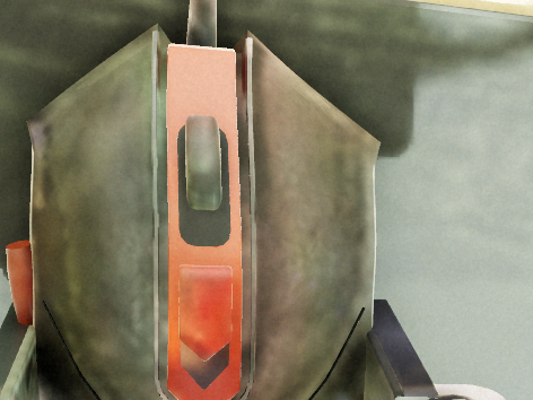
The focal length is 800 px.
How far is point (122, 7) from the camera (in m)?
0.162
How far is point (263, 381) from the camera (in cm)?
13.4
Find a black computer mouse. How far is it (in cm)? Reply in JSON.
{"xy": [169, 191], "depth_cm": 13.2}
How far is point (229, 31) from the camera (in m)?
0.163
